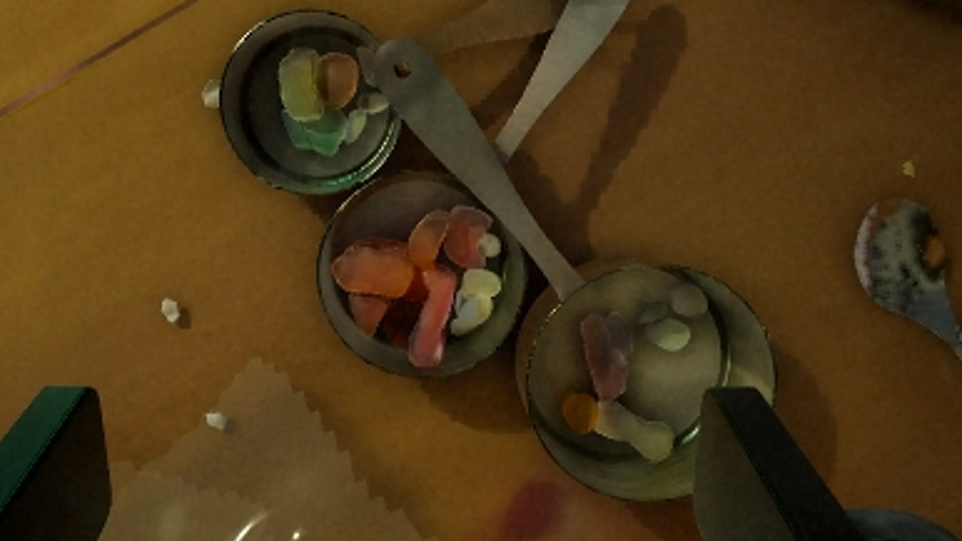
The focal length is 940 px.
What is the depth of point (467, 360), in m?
0.326
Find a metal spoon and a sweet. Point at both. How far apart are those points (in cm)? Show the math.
Metal spoon: pixel (913, 277), depth ≈ 35.3 cm
Sweet: pixel (300, 90), depth ≈ 32.1 cm
Difference in the image plane ≈ 23.5 cm
Depth difference = 35.3 − 32.1 = 3.2 cm
Total distance = √(difference in the image plane² + depth difference²) = √(23.5² + 3.2²) = 23.7 cm
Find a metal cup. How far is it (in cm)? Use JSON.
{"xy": [544, 345], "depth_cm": 35.3}
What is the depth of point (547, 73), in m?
0.312
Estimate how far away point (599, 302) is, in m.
0.351
